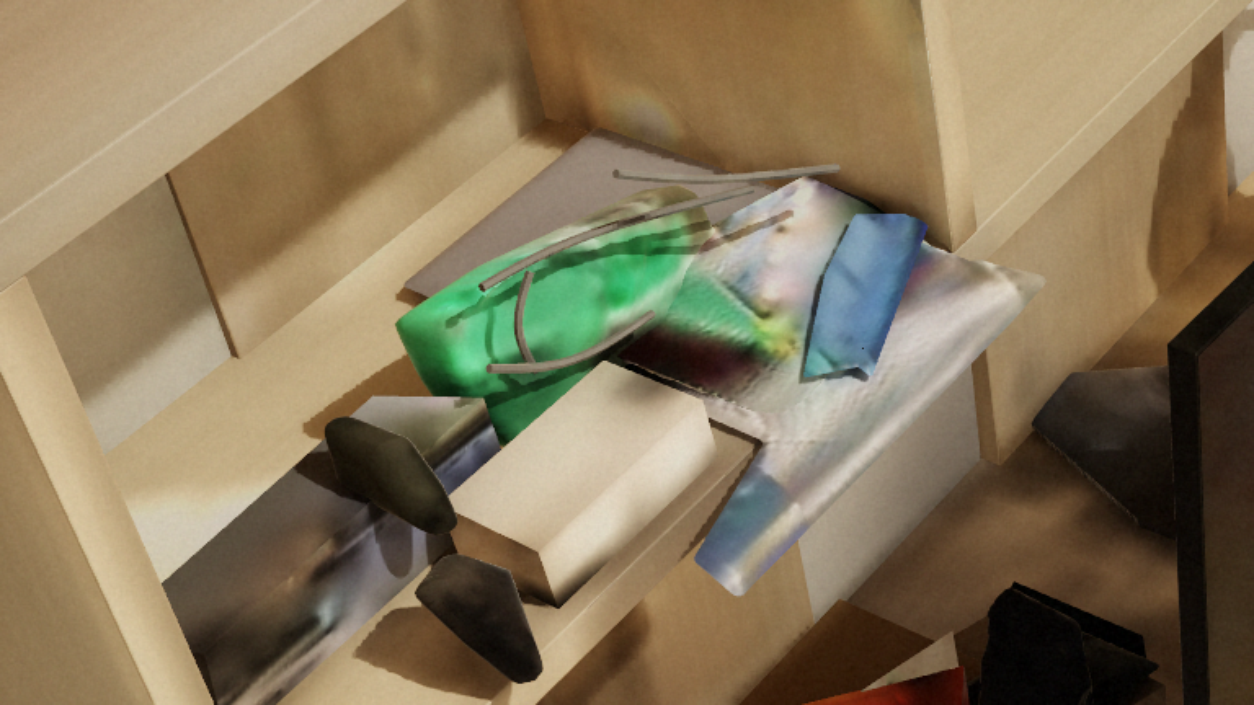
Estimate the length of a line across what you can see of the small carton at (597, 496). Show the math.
Physical span: about 5.9 cm
Edges: (529, 424), (635, 535)
Span in the image = sqrt((635 - 529)^2 + (535 - 424)^2) = 153 px
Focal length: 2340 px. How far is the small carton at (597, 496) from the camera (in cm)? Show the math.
Depth = focal length * physical span / span in the image = 2340 * 5.9 / 153 = 90.2 cm
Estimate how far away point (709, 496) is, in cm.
88.6
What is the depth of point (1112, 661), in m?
1.306
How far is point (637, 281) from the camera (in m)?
0.929
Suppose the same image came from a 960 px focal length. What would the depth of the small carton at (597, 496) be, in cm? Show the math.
Depth = focal length * physical span / span in the image = 960 * 5.9 / 153 = 37.0 cm
